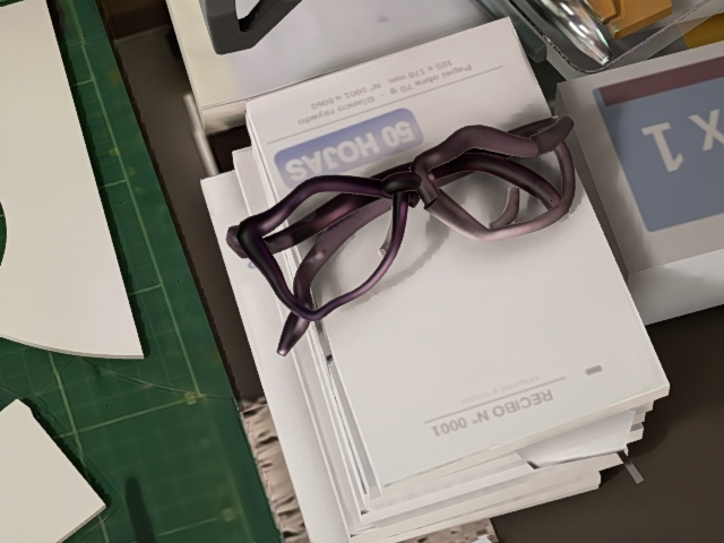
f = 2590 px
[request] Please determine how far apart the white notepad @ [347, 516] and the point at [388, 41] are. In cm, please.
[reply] 20.7 centimetres
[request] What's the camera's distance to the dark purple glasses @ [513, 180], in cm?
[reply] 93.0 centimetres
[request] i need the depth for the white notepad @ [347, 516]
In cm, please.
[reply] 92.5 centimetres
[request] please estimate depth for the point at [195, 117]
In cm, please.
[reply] 103.7 centimetres
